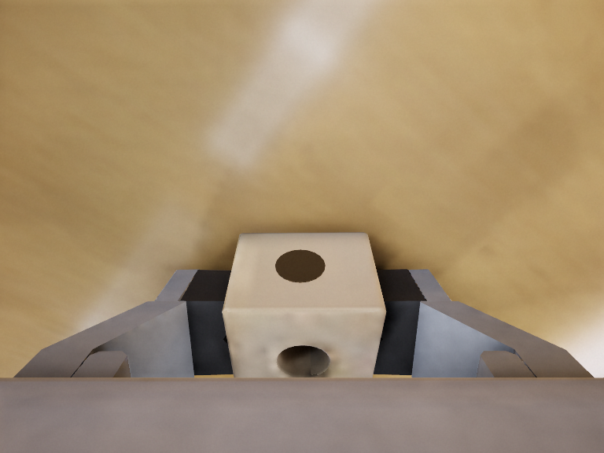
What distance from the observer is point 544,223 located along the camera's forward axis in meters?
0.089

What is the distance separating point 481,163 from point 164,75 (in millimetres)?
65

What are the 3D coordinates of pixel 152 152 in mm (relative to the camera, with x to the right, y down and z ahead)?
(-31, -15, 79)

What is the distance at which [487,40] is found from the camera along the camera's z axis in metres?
0.068

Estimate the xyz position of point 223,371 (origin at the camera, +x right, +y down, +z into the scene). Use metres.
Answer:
(-0.016, 0.030, 0.081)

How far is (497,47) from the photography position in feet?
0.224

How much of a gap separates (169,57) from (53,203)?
44 mm

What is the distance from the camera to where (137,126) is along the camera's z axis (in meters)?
0.076

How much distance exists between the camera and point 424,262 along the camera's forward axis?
0.315ft

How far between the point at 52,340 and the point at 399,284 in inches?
3.96

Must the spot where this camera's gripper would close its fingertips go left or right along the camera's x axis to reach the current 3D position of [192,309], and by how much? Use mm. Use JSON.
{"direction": "left", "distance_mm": 22}

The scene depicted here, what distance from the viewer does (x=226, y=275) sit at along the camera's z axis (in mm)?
86

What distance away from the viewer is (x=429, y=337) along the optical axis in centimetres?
7.4

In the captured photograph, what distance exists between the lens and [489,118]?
7.5 centimetres

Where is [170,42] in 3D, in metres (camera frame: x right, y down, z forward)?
(-0.023, -0.032, 0.068)

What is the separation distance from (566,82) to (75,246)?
0.363 ft

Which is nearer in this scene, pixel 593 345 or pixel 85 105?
pixel 85 105

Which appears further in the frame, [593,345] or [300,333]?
[593,345]

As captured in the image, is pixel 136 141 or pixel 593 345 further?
pixel 593 345

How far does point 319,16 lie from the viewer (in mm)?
65

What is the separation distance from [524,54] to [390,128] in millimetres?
26

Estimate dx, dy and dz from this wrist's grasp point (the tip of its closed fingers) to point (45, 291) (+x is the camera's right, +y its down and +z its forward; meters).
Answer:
(-0.068, 0.000, 0.005)

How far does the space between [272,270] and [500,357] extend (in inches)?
1.69

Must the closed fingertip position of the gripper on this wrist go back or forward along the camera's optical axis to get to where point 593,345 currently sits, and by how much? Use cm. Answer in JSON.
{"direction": "forward", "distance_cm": 1.8}

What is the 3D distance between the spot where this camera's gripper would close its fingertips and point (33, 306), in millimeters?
74
